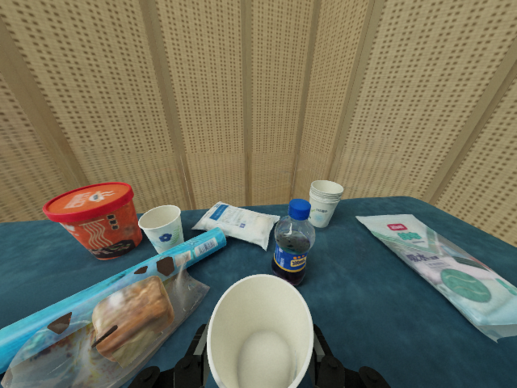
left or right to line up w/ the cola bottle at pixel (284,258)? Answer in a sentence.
The answer is right.
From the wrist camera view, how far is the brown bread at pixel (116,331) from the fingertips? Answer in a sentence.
I estimate 149 mm.
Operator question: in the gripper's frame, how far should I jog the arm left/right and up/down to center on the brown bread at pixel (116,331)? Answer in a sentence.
Move the gripper 144 mm left and 25 mm down.
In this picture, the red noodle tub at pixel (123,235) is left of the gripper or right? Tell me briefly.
Left, as far as I can tell.
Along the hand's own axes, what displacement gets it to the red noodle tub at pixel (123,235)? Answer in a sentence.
In the end effector's own frame, reaching the red noodle tub at pixel (123,235) takes a move of 265 mm left, 43 mm up and 174 mm forward.
